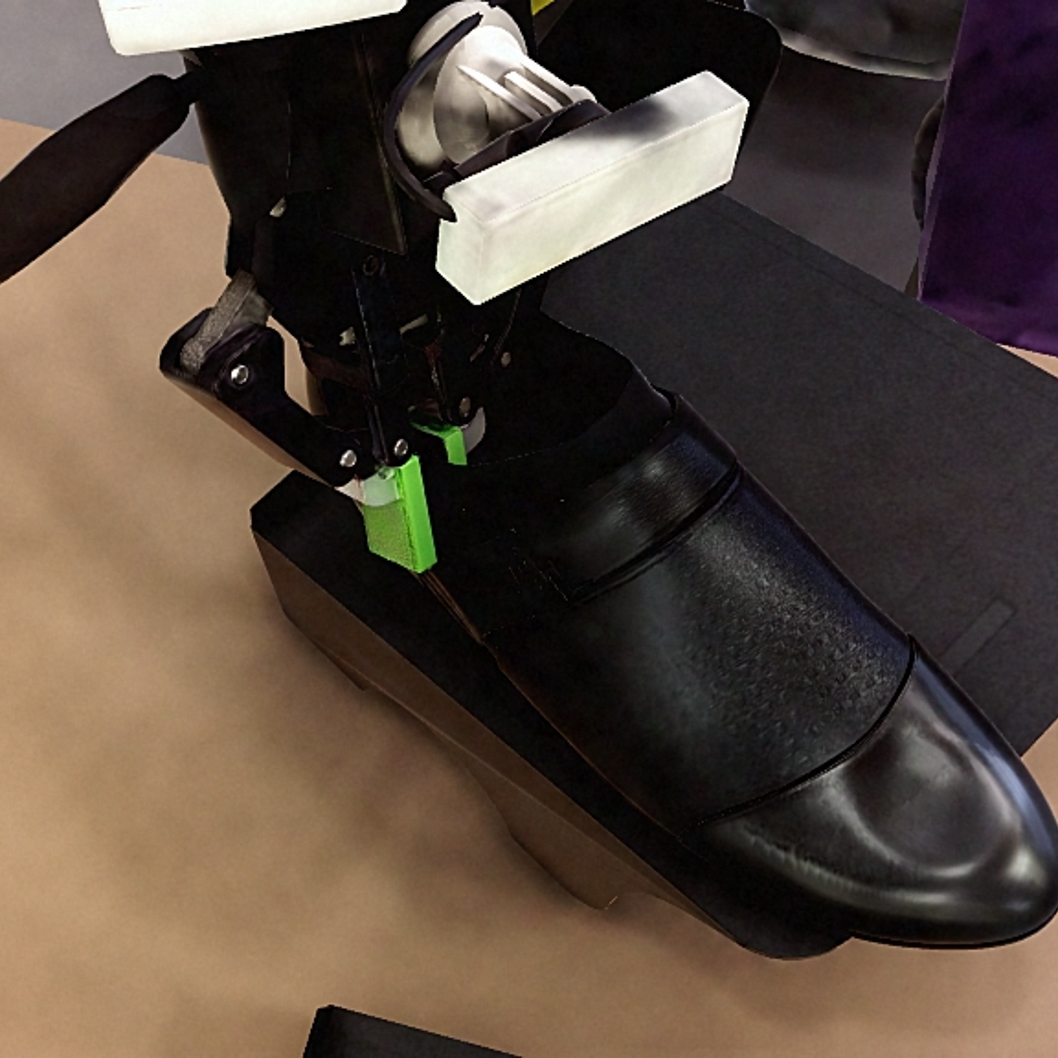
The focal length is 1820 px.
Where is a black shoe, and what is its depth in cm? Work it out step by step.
Location: (799, 708)
Endpoints: (613, 790), (841, 571)
Apparent size = sqrt((841 - 613)^2 + (790 - 571)^2) = 316 px
True size: about 9.0 cm
Depth = focal length * true size / apparent size = 1820 * 9.0 / 316 = 51.8 cm
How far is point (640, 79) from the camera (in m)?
1.315
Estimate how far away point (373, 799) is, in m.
0.660
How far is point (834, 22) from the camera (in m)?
1.637
